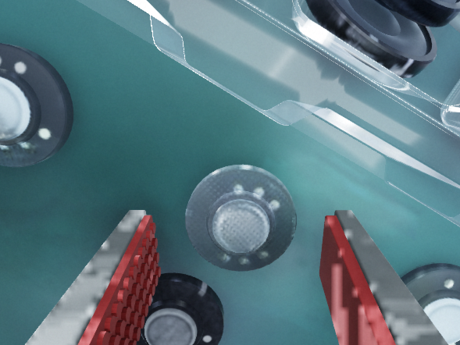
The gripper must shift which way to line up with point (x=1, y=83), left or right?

Left

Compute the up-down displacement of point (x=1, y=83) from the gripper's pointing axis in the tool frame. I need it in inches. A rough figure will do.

Up 2 inches

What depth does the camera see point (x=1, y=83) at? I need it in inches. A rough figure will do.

4 inches

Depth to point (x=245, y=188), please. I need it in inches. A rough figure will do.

4 inches

